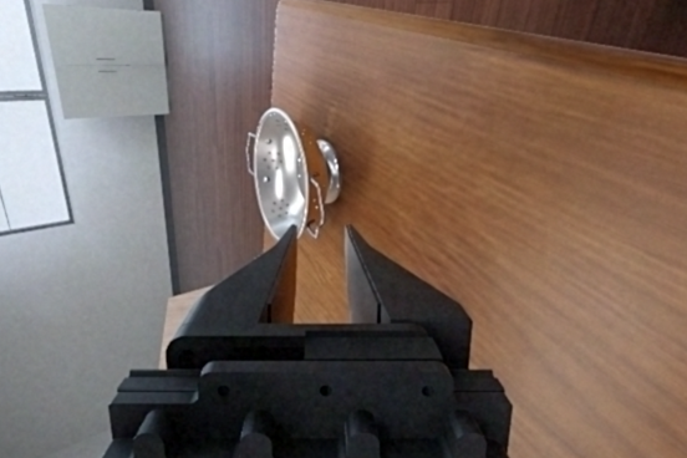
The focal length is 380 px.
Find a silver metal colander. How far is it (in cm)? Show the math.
Pixel: (311, 163)
Edges: (277, 108), (315, 238)
Span in the image = √((315 − 277)² + (238 − 108)²) = 135 px
True span ≈ 9.0 cm
Depth = focal length × true span / span in the image = 380 × 9.0 / 135 = 25.3 cm
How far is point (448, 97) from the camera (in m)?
0.18
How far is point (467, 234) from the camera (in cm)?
18.7
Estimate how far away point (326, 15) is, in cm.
25.9
